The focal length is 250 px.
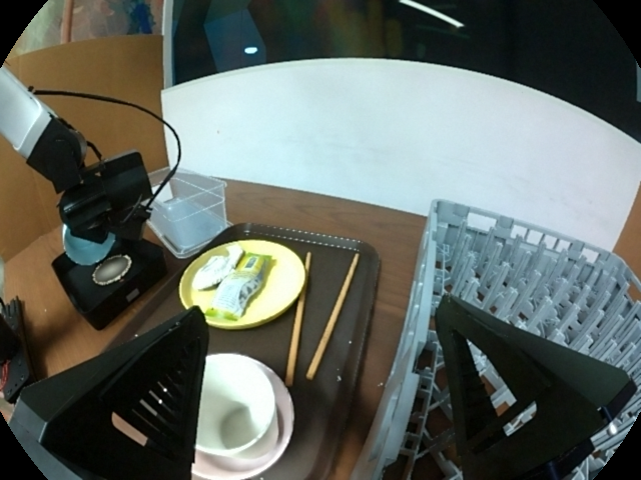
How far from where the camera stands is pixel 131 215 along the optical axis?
0.239 meters

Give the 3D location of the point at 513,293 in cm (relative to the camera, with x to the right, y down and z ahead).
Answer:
(21.5, 6.0, 21.8)

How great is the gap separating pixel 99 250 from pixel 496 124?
2.866ft

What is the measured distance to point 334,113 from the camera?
557mm

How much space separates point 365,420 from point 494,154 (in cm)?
55.4

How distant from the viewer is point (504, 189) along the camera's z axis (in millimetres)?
461

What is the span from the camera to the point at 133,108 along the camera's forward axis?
672mm

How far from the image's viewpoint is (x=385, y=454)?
100 millimetres

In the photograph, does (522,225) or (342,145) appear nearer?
(522,225)

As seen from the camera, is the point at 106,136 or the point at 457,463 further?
the point at 106,136

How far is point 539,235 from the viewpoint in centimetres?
45.8

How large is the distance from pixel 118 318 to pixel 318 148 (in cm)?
57.9

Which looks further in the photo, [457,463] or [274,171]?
[274,171]

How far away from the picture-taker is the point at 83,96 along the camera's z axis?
16.8cm

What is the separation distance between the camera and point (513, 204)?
465 mm

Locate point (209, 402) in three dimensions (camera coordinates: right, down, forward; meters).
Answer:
(-0.095, 0.139, 0.168)

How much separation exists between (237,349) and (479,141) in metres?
0.590
